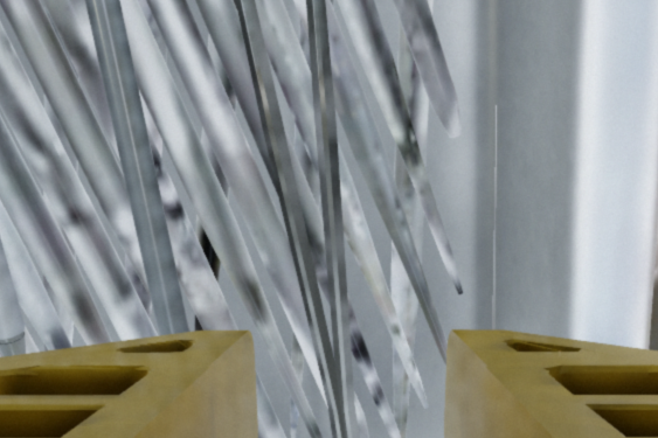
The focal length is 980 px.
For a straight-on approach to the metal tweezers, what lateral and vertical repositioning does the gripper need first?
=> 0.5 centimetres to the left, 1.7 centimetres up
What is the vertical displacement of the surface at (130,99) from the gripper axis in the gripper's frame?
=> 1.3 centimetres up
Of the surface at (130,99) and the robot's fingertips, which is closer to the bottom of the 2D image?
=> The robot's fingertips
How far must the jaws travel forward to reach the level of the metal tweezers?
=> 5.7 centimetres
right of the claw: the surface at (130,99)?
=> No
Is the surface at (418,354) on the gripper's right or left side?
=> Right
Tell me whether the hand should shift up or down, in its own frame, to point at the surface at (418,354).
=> Down
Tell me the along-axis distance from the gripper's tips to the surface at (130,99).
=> 5.7 centimetres
